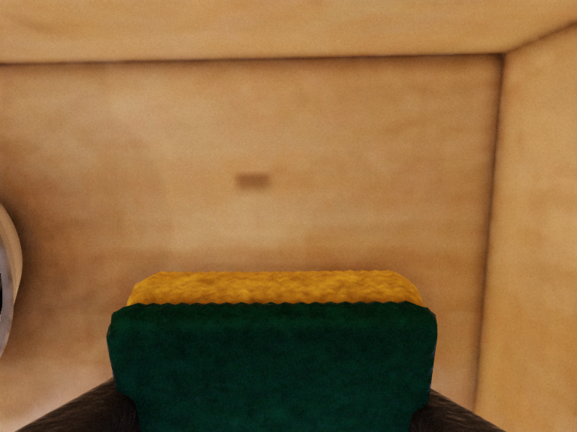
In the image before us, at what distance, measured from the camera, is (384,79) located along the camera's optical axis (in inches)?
3.84

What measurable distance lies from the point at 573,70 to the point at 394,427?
0.078 meters

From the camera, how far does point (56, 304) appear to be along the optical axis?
0.109 m

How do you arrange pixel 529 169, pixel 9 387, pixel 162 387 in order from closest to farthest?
pixel 162 387 < pixel 529 169 < pixel 9 387

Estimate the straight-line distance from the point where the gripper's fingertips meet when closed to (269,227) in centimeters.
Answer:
4.1

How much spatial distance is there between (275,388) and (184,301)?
2.2 cm

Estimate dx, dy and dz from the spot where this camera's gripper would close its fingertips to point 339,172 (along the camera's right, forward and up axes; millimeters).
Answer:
(17, 19, 51)

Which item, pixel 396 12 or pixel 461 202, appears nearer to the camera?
pixel 396 12

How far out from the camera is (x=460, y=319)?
110 millimetres

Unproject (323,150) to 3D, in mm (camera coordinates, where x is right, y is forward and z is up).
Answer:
(10, 101, 18)

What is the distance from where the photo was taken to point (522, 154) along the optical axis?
0.294 ft

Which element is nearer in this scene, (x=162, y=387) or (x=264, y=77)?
(x=162, y=387)

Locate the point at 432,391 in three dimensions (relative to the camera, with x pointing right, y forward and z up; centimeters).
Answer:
(2.7, 6.9, -3.3)

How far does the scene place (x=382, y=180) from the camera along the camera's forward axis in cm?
10.2

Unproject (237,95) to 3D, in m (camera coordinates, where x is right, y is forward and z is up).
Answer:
(-0.014, 0.098, 0.033)

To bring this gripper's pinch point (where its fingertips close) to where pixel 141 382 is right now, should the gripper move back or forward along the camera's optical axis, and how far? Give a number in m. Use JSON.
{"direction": "back", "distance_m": 0.021}

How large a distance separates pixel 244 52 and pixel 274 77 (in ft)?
0.034

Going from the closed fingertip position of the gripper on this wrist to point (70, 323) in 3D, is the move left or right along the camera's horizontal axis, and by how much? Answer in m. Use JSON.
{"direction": "left", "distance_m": 0.063}

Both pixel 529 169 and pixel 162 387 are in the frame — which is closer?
pixel 162 387

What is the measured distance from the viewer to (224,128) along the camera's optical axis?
0.327 ft

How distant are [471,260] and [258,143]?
71mm

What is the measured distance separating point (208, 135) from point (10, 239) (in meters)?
0.057

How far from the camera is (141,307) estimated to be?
0.062m

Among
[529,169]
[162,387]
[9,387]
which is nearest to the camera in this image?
[162,387]

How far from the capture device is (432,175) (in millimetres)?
102

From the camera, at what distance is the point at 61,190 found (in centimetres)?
10.3
